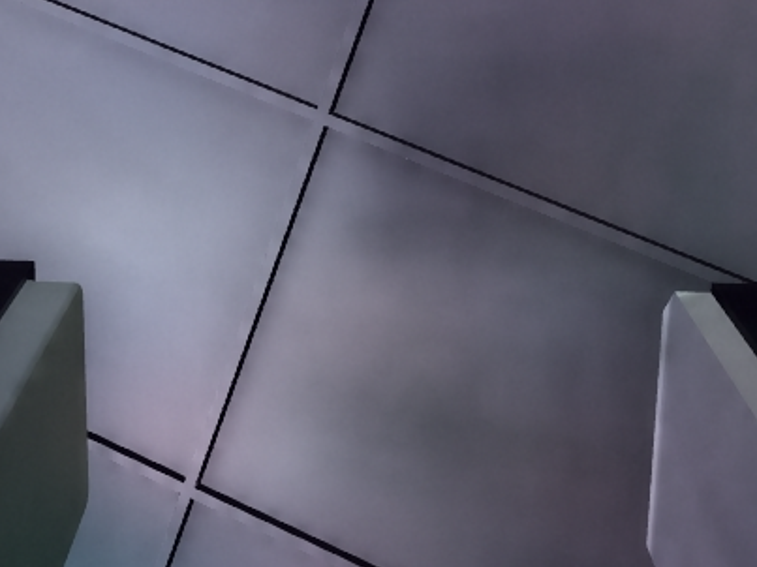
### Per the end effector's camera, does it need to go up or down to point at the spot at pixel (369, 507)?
down

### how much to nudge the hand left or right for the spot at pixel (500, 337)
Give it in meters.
right by 0.011 m

